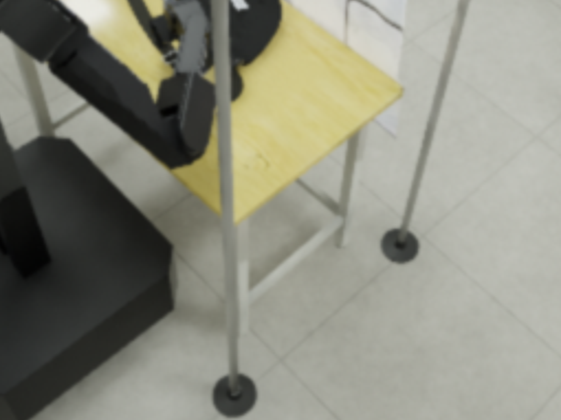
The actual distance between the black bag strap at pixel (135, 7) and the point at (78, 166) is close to 0.55 m.
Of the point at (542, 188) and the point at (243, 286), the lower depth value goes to the point at (243, 286).
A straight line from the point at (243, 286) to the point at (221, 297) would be 0.33 m long.
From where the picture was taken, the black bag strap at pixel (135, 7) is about 2.19 m away.
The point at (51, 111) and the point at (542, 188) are 1.65 m apart.
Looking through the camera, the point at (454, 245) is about 2.70 m away.
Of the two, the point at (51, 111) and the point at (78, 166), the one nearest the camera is the point at (78, 166).
